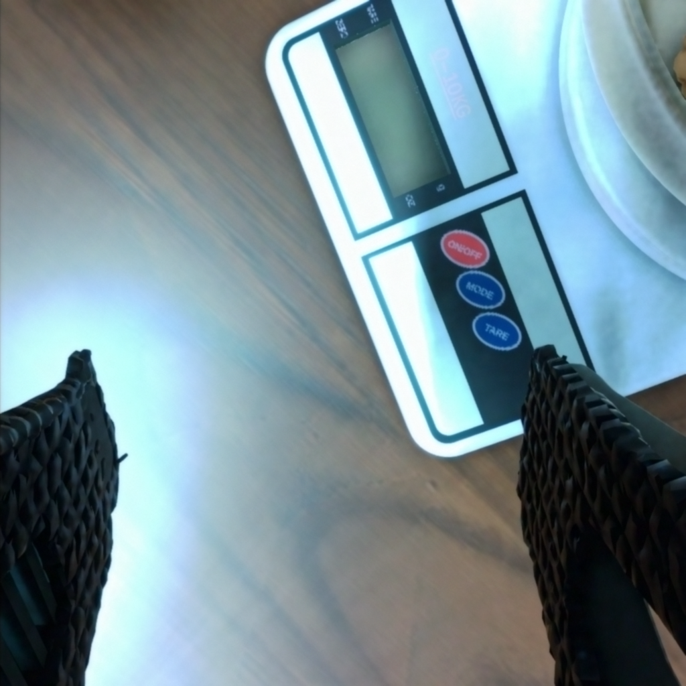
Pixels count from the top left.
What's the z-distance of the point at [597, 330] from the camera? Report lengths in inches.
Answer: about 8.3 inches
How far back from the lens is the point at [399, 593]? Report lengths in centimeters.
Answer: about 23.8 centimeters
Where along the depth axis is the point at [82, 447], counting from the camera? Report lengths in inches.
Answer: about 3.1 inches
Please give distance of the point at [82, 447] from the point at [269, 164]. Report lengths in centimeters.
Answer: about 16.9 centimeters
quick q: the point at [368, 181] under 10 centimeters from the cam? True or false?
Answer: false
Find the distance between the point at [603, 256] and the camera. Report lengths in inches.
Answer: about 8.2 inches
